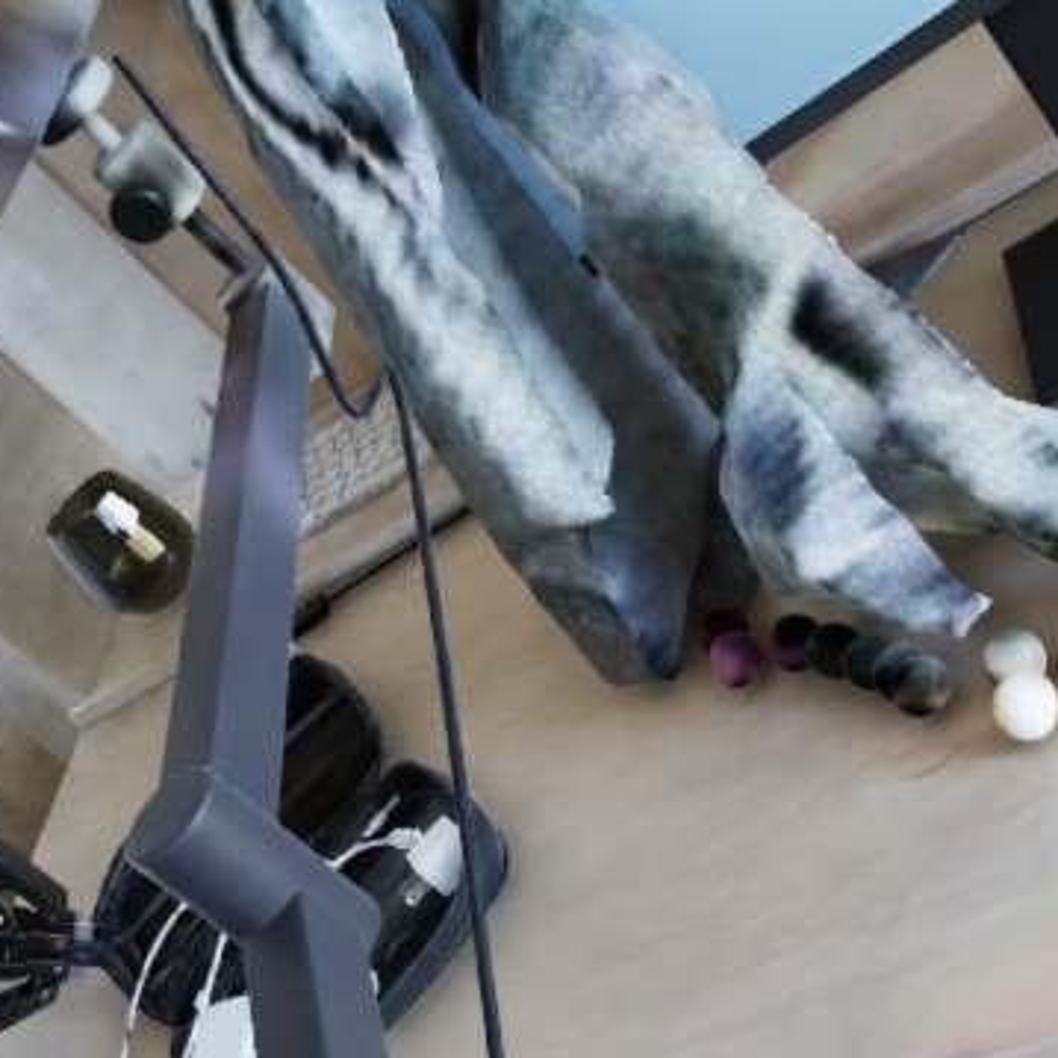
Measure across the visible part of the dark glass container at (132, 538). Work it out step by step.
Actual size: about 8.9 cm
Edges: (85, 586), (167, 504)
Size in pixels = sqrt((167 - 85)^2 + (586 - 504)^2) = 116 px
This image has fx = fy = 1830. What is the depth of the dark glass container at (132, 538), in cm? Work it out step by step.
Distance from the camera = focal length * actual size / size in pixels = 1830 * 8.9 / 116 = 140.4 cm
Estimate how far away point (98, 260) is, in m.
1.46
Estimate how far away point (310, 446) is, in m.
1.41
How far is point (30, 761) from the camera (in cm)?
171.1
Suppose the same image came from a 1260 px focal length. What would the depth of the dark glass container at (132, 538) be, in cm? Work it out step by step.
Distance from the camera = focal length * actual size / size in pixels = 1260 * 8.9 / 116 = 96.7 cm
